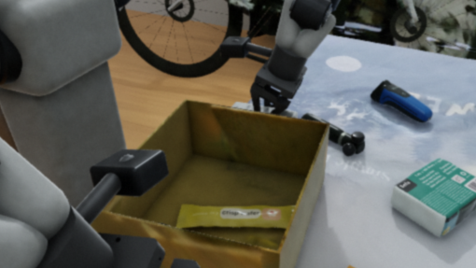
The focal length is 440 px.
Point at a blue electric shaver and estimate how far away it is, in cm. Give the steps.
Location: (421, 111)
Edge pixels: (376, 87), (429, 119)
Size in the image = sqrt((429 - 376)^2 + (119 - 87)^2) = 62 px
Actual size: about 13.5 cm
Distance = focal length * actual size / size in the image = 440 * 13.5 / 62 = 95.8 cm
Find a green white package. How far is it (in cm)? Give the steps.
Location: (440, 195)
Edge pixels: (409, 175), (469, 215)
Size in the image = sqrt((469 - 409)^2 + (215 - 175)^2) = 72 px
Actual size: about 10.8 cm
Distance = focal length * actual size / size in the image = 440 * 10.8 / 72 = 66.0 cm
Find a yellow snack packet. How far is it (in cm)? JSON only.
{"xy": [259, 218], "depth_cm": 65.4}
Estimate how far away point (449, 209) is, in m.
0.646
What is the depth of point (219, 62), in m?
2.104
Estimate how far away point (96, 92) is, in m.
0.748
